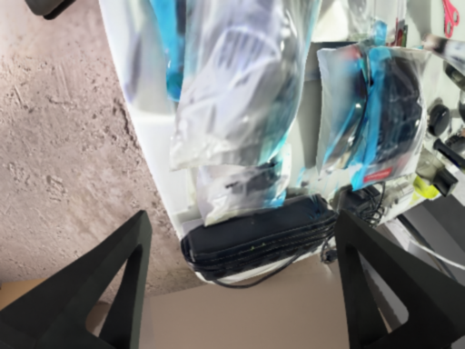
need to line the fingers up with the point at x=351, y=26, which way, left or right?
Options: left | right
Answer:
right
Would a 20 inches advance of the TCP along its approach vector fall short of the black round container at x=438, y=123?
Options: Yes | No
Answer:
No
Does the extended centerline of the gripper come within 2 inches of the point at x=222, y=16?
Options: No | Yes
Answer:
No
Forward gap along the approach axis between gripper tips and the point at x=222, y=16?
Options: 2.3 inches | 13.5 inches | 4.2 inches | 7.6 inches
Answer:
2.3 inches
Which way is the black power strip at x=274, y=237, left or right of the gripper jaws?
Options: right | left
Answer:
right
